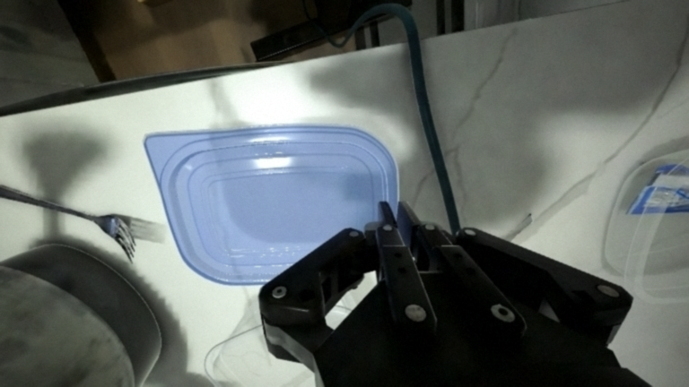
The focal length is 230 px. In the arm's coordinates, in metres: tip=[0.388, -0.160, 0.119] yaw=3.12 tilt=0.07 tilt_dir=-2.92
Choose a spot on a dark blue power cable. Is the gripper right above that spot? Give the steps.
Dark blue power cable: at (443, 186)
Where the gripper would land: (375, 185)
Error right in the image ≈ 0.050 m
Error up in the image ≈ 0.010 m
Image right, in the arm's axes = (cos(yaw), sin(yaw)) = (cos(3.12), sin(3.12)) = (-1.000, 0.022)
Image up, in the arm's axes = (-sin(yaw), cos(yaw)) = (-0.022, -1.000)
Move = error right × image right + error up × image up = 0.050 × (-1.000, 0.022) + 0.010 × (-0.022, -1.000) = (-0.050, -0.009) m
Target = tip + move = (0.388, -0.160) + (-0.050, -0.009) = (0.338, -0.169) m
Distance to move = √((-0.050)² + (-0.009)²) = 0.051 m
Lined up (within 0.02 m)? 0.051 ≥ 0.02, so no
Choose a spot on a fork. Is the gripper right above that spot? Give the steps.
Fork: at (107, 221)
Where the gripper would land: (375, 185)
Error right in the image ≈ -0.255 m
Error up in the image ≈ -0.027 m
Image right, in the arm's axes = (cos(yaw), sin(yaw)) = (cos(3.12), sin(3.12)) = (-1.000, 0.022)
Image up, in the arm's axes = (-sin(yaw), cos(yaw)) = (-0.022, -1.000)
Move = error right × image right + error up × image up = -0.255 × (-1.000, 0.022) + (-0.027) × (-0.022, -1.000) = (0.256, 0.021) m
Target = tip + move = (0.388, -0.160) + (0.256, 0.021) = (0.644, -0.139) m
Distance to move = √(0.256² + 0.021²) = 0.257 m
Lined up (within 0.02 m)? 0.257 ≥ 0.02, so no
